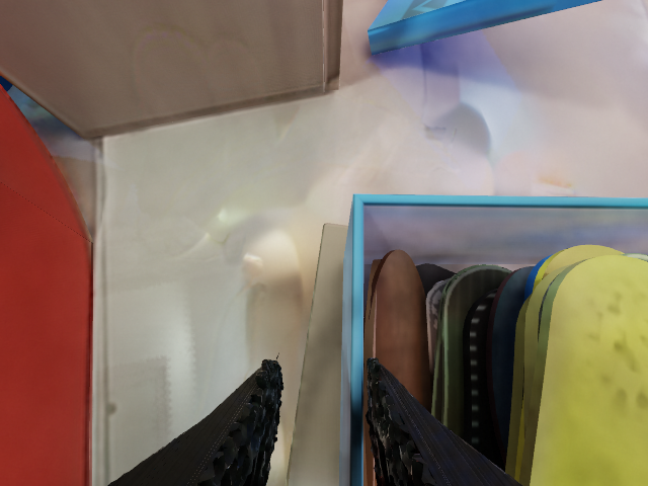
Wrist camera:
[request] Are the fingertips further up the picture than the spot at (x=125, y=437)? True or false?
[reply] True.
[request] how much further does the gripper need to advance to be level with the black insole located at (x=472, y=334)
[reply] That'd be 5.0cm.
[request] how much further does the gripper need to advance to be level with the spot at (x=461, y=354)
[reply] That'd be 5.0cm.
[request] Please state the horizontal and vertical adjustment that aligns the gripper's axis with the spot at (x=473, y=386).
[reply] It's 7.2cm right and 3.9cm down.
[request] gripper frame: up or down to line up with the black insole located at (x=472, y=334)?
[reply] Move down.
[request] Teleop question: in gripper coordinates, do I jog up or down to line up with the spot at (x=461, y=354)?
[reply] You'd move down.
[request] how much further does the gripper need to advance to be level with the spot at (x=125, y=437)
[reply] That'd be 12.2cm.
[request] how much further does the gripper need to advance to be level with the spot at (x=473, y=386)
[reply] That'd be 3.6cm.
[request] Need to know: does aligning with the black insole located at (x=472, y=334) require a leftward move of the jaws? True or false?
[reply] False.
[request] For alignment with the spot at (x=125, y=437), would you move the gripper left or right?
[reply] Left for the spot at (x=125, y=437).
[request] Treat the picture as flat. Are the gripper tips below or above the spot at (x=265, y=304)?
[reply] The gripper tips appear below the spot at (x=265, y=304) in the picture.
